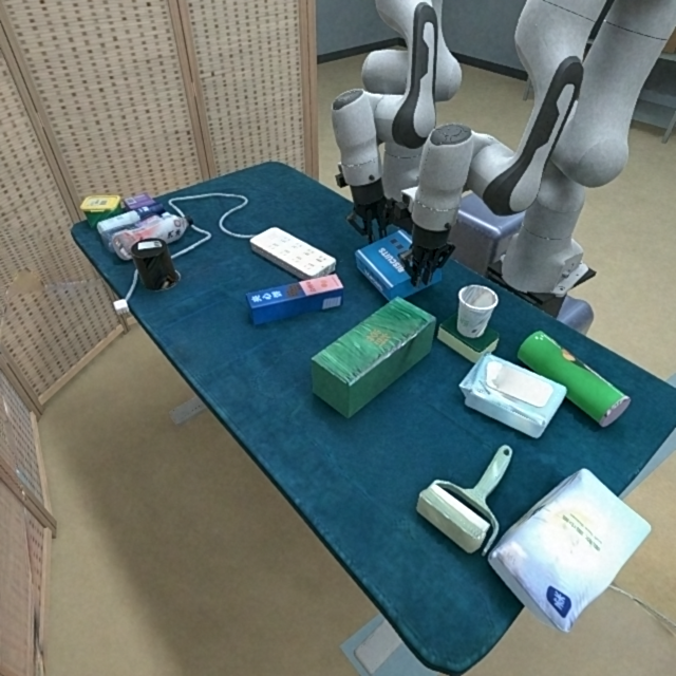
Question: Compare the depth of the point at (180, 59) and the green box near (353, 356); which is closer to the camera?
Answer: green box near (353, 356)

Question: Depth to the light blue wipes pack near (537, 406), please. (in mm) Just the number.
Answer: 856

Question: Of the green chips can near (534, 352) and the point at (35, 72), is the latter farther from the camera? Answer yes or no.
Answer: yes

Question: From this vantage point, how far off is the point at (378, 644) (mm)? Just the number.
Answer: 1255

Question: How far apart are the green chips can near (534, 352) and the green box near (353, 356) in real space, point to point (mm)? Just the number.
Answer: 358

